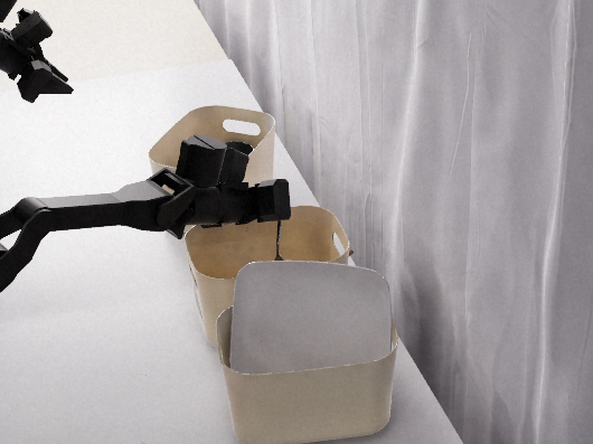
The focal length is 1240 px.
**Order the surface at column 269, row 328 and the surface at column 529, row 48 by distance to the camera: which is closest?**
the surface at column 529, row 48

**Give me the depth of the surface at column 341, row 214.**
2.50m

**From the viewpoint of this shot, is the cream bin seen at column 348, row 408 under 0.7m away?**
no

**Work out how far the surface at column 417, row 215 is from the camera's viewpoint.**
1.98m

